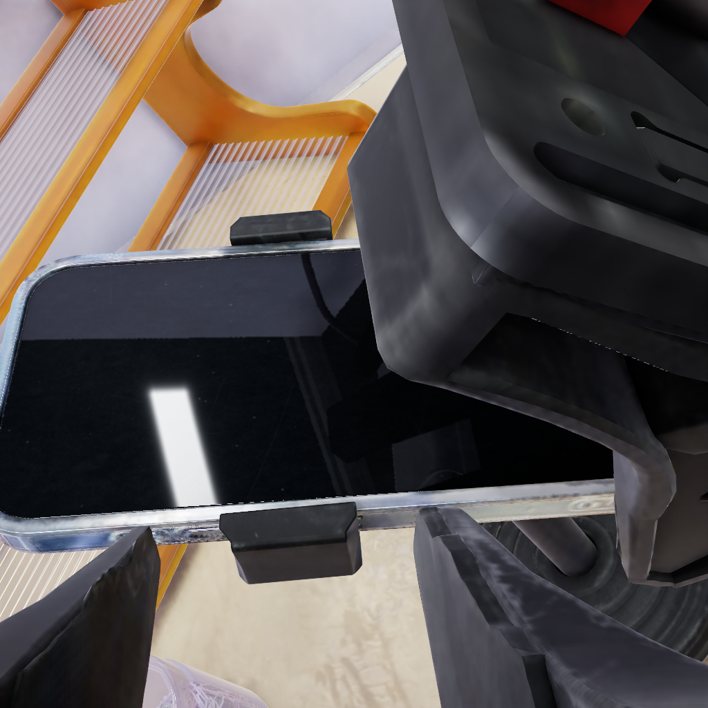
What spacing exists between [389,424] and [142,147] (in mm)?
567

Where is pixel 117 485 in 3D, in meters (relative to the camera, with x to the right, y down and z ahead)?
(-0.048, 0.027, 0.166)

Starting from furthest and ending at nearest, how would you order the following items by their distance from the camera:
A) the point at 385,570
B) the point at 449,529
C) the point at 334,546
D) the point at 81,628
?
the point at 385,570 → the point at 334,546 → the point at 449,529 → the point at 81,628

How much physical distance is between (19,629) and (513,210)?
0.084 meters

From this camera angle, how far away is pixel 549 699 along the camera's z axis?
0.079 m

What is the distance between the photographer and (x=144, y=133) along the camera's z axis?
670 millimetres

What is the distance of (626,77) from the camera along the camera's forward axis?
0.209 ft

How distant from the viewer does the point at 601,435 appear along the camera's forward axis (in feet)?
0.219

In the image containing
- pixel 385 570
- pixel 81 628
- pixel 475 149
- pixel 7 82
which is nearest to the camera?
pixel 475 149

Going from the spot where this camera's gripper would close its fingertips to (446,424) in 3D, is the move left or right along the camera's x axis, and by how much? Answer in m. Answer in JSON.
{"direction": "right", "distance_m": 0.030}

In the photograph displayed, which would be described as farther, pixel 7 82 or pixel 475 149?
pixel 7 82

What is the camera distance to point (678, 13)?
7.6cm

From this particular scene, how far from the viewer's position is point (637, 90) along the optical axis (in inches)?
2.48

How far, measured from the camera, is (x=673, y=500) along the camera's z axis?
0.122 metres

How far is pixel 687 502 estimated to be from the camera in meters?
0.123

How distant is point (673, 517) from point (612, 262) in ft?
0.308

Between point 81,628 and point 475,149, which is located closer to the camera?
point 475,149

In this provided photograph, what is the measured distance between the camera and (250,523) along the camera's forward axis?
0.157 metres

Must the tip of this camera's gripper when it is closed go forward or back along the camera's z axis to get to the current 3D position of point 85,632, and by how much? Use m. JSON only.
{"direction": "back", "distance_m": 0.038}

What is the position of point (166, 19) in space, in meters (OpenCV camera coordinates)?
(-0.110, -0.197, 0.480)

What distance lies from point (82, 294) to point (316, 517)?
0.085m

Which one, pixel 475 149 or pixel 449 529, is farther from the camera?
pixel 449 529

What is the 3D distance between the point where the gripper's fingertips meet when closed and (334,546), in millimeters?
17

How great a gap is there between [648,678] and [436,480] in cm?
9.4

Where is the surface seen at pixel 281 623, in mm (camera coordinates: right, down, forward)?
(-37, 138, 416)

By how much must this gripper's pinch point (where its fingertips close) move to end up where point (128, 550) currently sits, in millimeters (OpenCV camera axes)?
(-26, 6, -12)

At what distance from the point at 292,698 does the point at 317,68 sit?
0.501 meters
